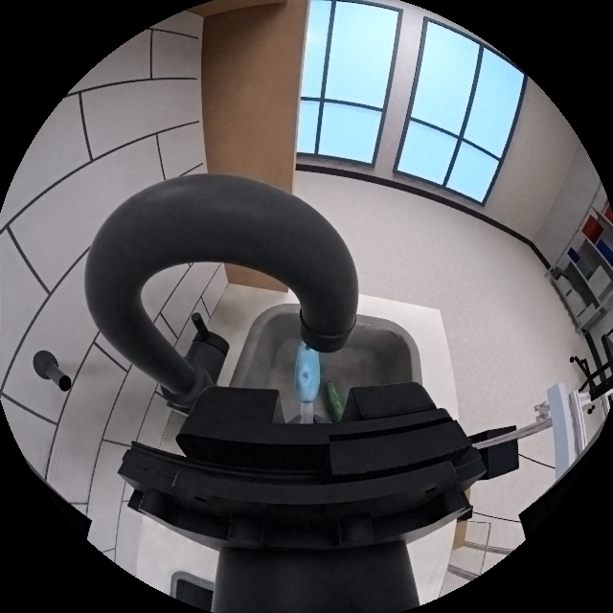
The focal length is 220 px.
Say whether the arm needs to shift left or right to align with the tap lever near (208, 339). Tell me briefly.
=> From what I can see, left.
Along the line the hand is pointing, how far ahead of the fingertips does the tap lever near (208, 339) lie (m)? Answer in a sentence.
=> That'd be 0.035m.
In the wrist image, what vertical offset does the tap lever near (208, 339) have from the end effector's pointing axis (m)? Tell me briefly.
=> 0.047m up relative to the gripper axis.
